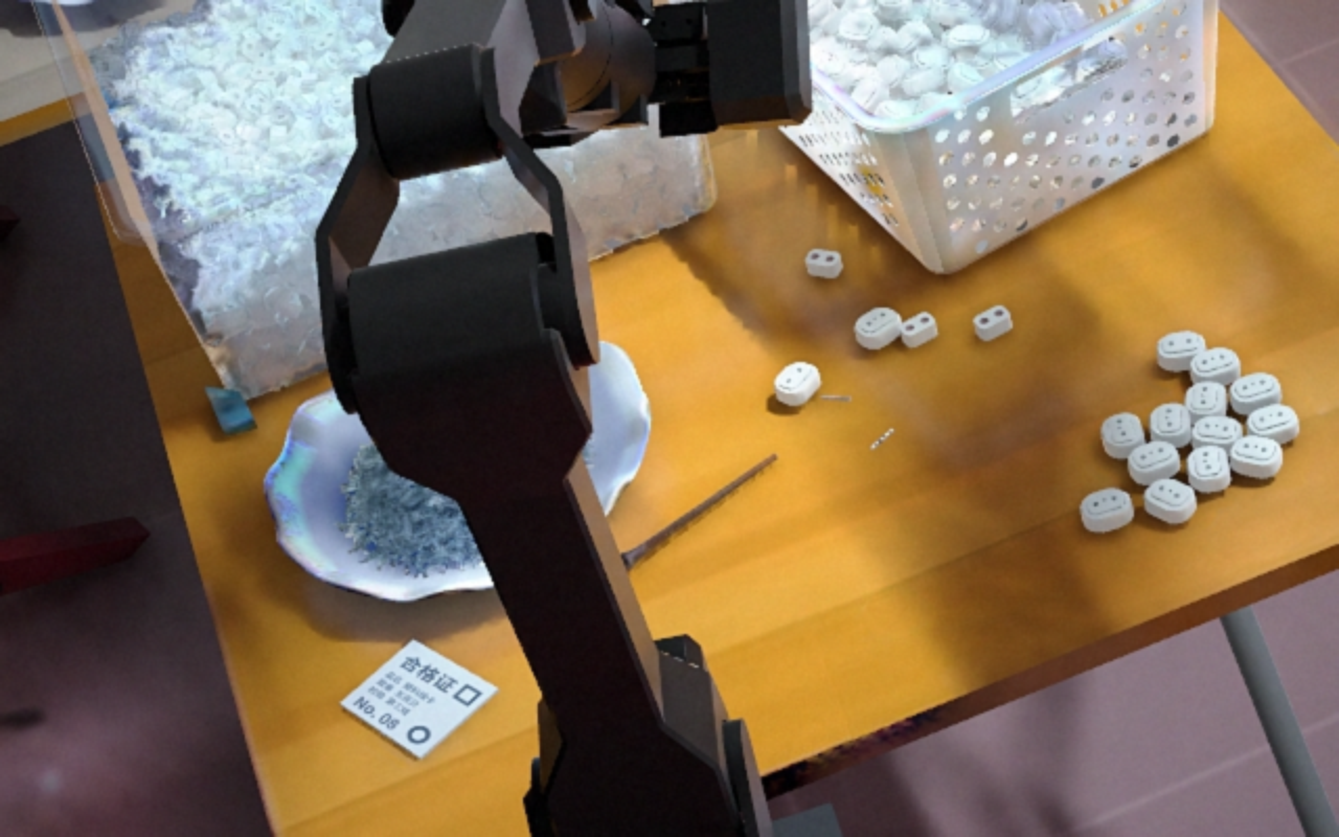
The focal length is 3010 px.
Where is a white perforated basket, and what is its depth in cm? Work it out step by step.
Position in the image: (934, 237)
Endpoints: (832, 178), (1215, 87)
Size in pixels = sqrt((1215 - 832)**2 + (178 - 87)**2) = 394 px
Actual size ~ 19.6 cm
Depth = focal length * actual size / size in pixels = 3010 * 19.6 / 394 = 149.7 cm
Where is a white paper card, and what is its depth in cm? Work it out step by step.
Position in the image: (438, 691)
Endpoints: (379, 732), (455, 665)
Size in pixels = sqrt((455 - 379)**2 + (732 - 665)**2) = 101 px
Actual size ~ 4.7 cm
Depth = focal length * actual size / size in pixels = 3010 * 4.7 / 101 = 140.1 cm
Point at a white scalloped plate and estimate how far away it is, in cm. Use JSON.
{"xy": [296, 486], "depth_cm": 146.0}
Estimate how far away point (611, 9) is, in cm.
128.0
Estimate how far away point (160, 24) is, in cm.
168.1
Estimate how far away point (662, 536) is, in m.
1.40
